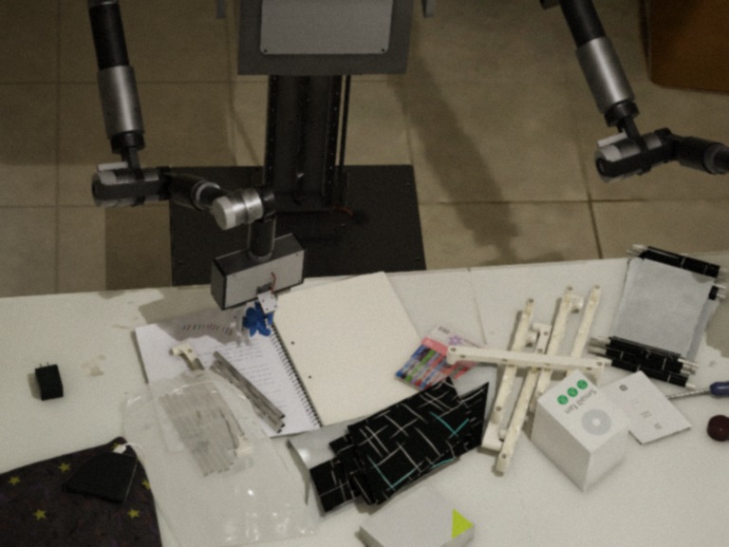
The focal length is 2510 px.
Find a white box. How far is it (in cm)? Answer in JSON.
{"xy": [573, 437], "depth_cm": 407.6}
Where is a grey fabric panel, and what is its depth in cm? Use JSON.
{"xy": [679, 280], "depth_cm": 443.1}
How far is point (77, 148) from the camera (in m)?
5.691
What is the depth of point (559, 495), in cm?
412.5
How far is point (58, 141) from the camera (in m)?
5.704
